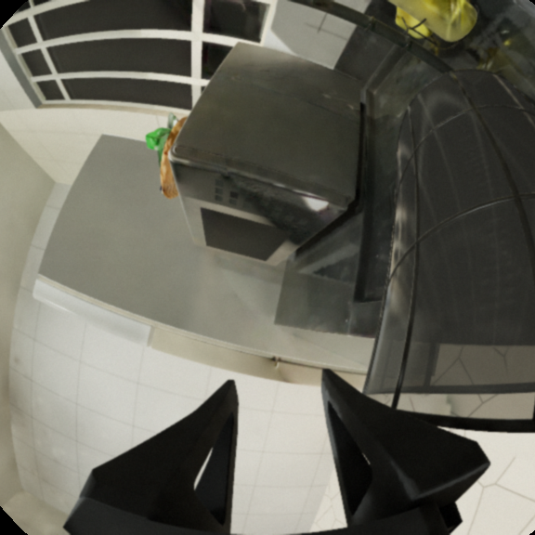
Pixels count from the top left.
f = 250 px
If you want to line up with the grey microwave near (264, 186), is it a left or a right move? Left, judging by the image.
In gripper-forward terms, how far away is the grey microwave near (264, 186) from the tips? 28.8 centimetres or so.
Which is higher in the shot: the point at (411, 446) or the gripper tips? In the shot, the gripper tips appear higher than the point at (411, 446).
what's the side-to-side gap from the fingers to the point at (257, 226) About 3.1 centimetres left, I think.
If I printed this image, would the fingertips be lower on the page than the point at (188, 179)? Yes.
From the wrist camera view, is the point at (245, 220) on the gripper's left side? Yes
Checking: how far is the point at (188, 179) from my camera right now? Maybe 37.2 centimetres.
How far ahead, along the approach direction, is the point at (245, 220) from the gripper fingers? 42.3 centimetres in the pointing direction.
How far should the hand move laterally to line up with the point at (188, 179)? Looks like 13.7 centimetres left.
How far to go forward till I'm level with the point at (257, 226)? That'd be 43.6 centimetres.
